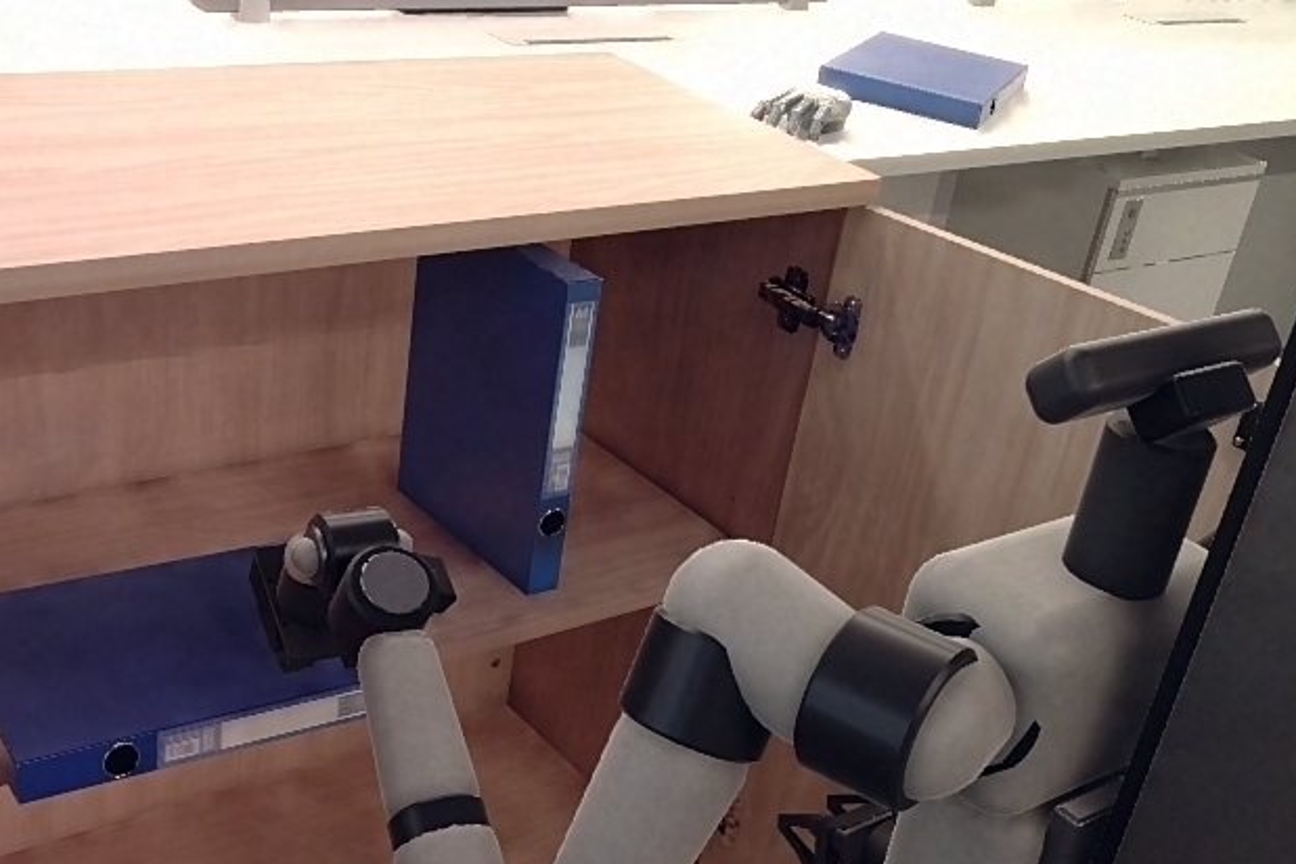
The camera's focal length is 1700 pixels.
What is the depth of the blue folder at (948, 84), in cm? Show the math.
Real size ≈ 26.5 cm
Endpoints: (835, 58), (1011, 99)
Size in pixels = √((1011 - 835)² + (99 - 58)²) = 181 px
Depth = focal length · real size / size in pixels = 1700 · 26.5 / 181 = 248.9 cm
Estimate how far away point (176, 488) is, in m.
1.704
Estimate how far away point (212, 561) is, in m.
1.520
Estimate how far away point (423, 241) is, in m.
1.258
